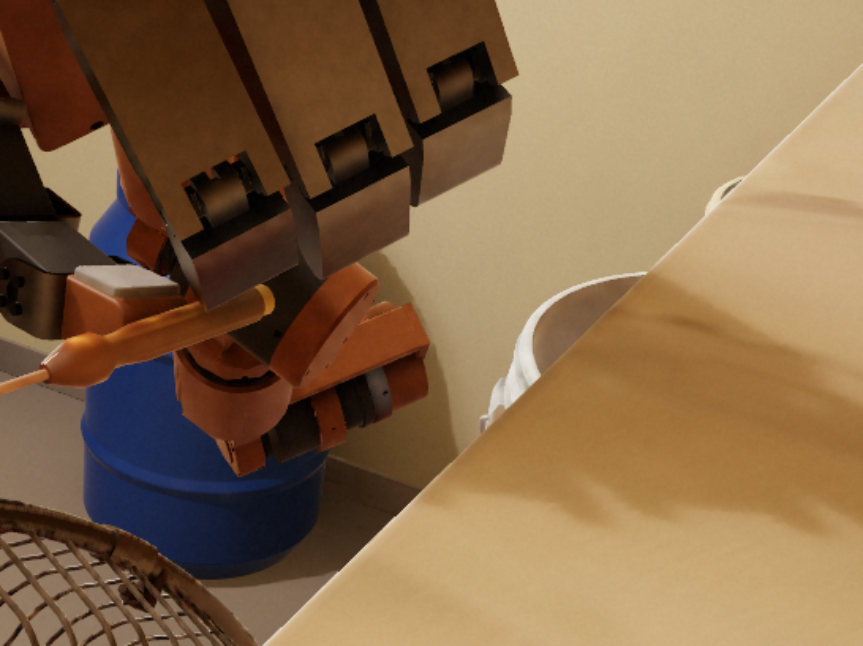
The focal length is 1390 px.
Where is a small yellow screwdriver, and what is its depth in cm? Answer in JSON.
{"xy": [89, 351], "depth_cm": 35.8}
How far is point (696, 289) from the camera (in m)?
0.422
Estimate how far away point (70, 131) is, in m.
0.491
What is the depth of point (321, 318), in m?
0.630
